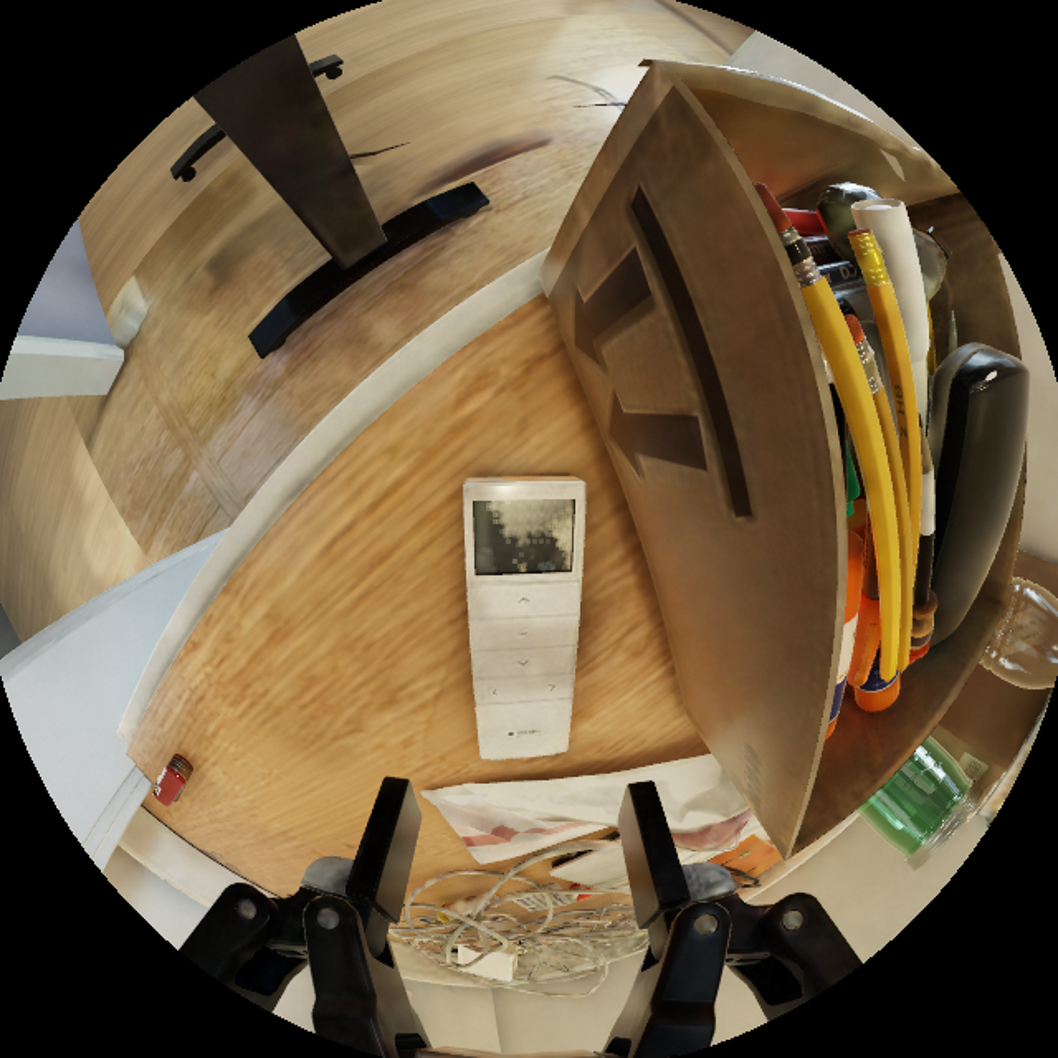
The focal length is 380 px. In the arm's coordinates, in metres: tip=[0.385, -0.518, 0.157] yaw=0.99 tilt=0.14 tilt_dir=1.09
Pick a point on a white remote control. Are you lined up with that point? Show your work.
White remote control: pixel (514, 538)
Going straight down, the gripper lands at: (501, 675)
Offset right in the picture ≈ 0.007 m
Offset up in the picture ≈ 0.057 m
Picture right, in the arm's axes = (cos(yaw), sin(yaw)) = (cos(0.99), sin(0.99)) = (0.549, 0.836)
Picture up, in the arm's axes = (-sin(yaw), cos(yaw)) = (-0.836, 0.549)
Move = offset right × picture right + offset up × picture up = 0.007 × (0.549, 0.836) + 0.057 × (-0.836, 0.549) = (-0.044, 0.037) m
Goal = tip + move = (0.385, -0.518) + (-0.044, 0.037) = (0.341, -0.481) m
Length of the move = √((-0.044)² + 0.037²) = 0.057 m
Lined up (within 0.02 m)? 0.057 ≥ 0.02, so no
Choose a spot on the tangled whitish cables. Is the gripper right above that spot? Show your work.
Tangled whitish cables: pixel (590, 843)
Going straight down, the gripper lands at: (501, 675)
Offset right in the picture ≈ 0.055 m
Offset up in the picture ≈ -0.171 m
Picture right, in the arm's axes = (cos(yaw), sin(yaw)) = (cos(0.99), sin(0.99)) = (0.549, 0.836)
Picture up, in the arm's axes = (-sin(yaw), cos(yaw)) = (-0.836, 0.549)
Move = offset right × picture right + offset up × picture up = 0.055 × (0.549, 0.836) + (-0.171) × (-0.836, 0.549) = (0.173, -0.048) m
Goal = tip + move = (0.385, -0.518) + (0.173, -0.048) = (0.558, -0.566) m
Length of the move = √(0.173² + (-0.048)²) = 0.180 m
Lined up (within 0.02 m)? 0.180 ≥ 0.02, so no
